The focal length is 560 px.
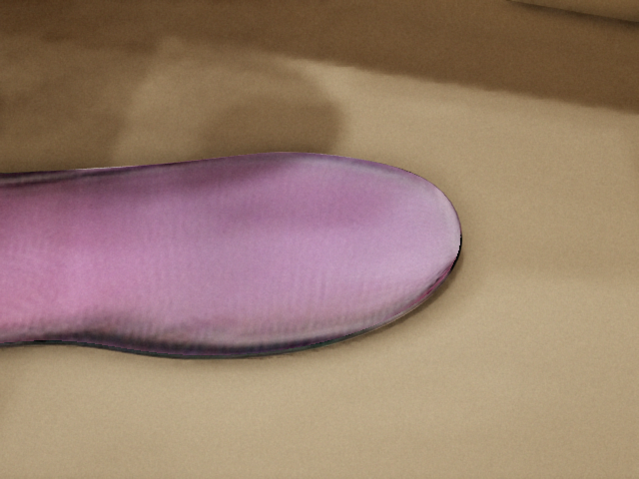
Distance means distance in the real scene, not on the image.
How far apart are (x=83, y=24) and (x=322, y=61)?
0.11 meters

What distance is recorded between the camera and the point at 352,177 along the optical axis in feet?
0.67

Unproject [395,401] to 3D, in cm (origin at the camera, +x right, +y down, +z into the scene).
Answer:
(2.4, 5.0, 17.4)

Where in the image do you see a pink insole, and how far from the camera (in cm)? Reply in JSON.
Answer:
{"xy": [330, 258], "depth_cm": 18.8}

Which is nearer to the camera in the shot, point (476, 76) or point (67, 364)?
point (67, 364)

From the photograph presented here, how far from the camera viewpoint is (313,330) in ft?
0.58

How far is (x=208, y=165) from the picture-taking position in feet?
0.67

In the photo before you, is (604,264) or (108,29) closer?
(604,264)

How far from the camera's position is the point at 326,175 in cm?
20.4

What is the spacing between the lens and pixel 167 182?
0.20 m

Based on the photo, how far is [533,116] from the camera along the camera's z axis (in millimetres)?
247

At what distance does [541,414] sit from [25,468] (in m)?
0.15

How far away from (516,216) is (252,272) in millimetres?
105

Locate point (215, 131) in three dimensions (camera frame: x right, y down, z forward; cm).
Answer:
(-4.1, -4.3, 22.3)

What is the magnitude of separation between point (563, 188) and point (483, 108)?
0.162 feet

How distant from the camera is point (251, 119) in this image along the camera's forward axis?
0.23 m

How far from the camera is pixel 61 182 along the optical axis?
19.6cm
